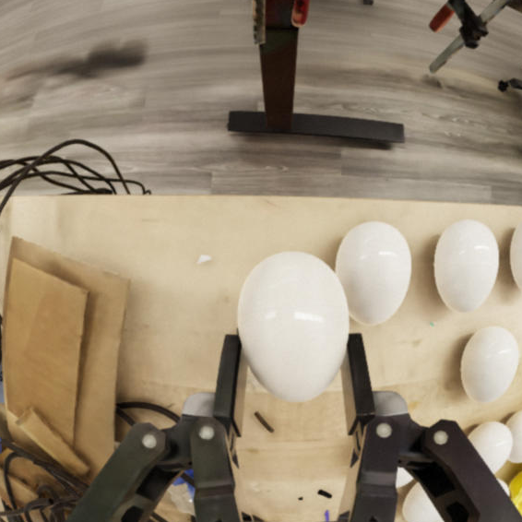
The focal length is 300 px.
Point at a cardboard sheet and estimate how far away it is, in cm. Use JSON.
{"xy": [38, 359], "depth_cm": 14.5}
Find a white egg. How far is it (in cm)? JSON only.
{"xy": [294, 288], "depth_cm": 10.4}
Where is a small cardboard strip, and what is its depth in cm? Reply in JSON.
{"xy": [35, 427], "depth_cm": 13.5}
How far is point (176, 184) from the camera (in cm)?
112.1
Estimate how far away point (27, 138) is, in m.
1.101
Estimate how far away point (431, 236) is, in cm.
20.0
